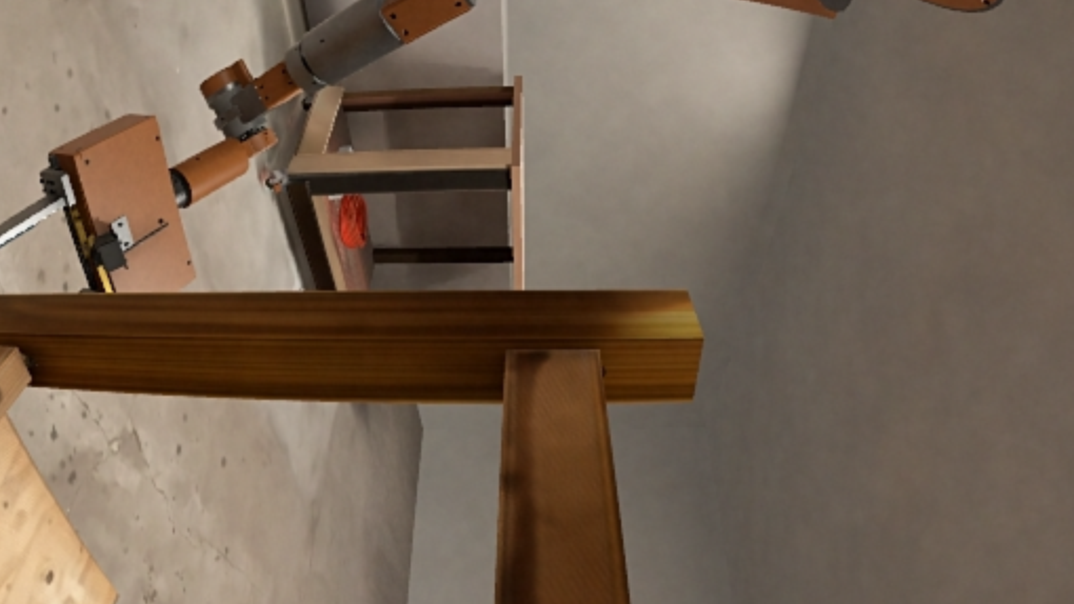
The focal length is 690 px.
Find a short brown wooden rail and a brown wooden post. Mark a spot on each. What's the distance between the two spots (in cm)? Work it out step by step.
Short brown wooden rail: at (565, 476), depth ≈ 26.3 cm
Brown wooden post: at (430, 354), depth ≈ 33.5 cm
Offset across the image ≈ 7.6 cm
Depth offset = 33.5 − 26.3 = 7.2 cm
Straight-line distance = √(offset across the image² + depth offset²) = √(7.6² + 7.2²) = 10.5 cm
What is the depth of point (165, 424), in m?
1.51
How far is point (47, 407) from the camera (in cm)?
105.6
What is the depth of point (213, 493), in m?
1.75
